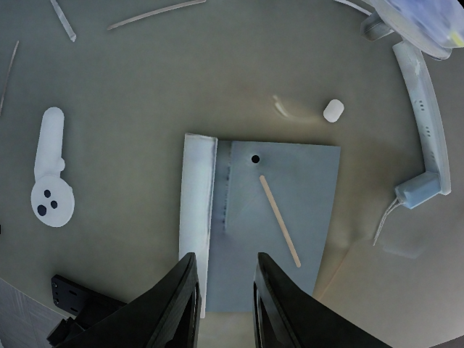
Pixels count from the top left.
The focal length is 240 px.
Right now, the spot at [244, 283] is 23.2 cm from the gripper tips.
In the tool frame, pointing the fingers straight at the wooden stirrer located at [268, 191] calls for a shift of 5.0 cm right and 5.5 cm down.
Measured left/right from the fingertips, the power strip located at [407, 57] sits 26.5 cm right.
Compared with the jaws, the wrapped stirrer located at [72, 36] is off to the left.
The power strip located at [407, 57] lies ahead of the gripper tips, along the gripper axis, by 22.1 cm.
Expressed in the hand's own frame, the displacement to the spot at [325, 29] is 13.8 cm right, 15.4 cm up and 25.1 cm forward.
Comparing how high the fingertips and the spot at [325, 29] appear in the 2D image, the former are lower.
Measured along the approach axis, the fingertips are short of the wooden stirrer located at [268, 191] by 17.8 cm.
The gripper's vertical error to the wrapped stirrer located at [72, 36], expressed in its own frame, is 16.0 cm up.
